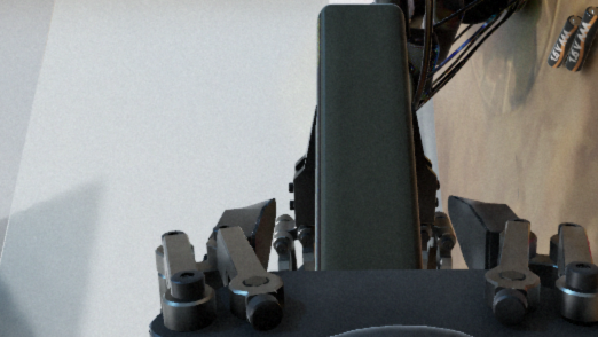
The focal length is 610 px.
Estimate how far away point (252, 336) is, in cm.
11.4
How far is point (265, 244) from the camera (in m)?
0.196
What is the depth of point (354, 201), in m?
0.263
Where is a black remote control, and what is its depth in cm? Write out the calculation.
Pixel: (366, 188)
Edge pixels: (316, 136), (413, 136)
Size in the image = 413 - 316 = 97 px
Real size: about 4.4 cm
Distance from the camera = focal length * real size / size in the image = 610 * 4.4 / 97 = 27.7 cm
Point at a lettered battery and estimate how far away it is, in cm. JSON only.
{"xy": [580, 53], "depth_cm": 37.0}
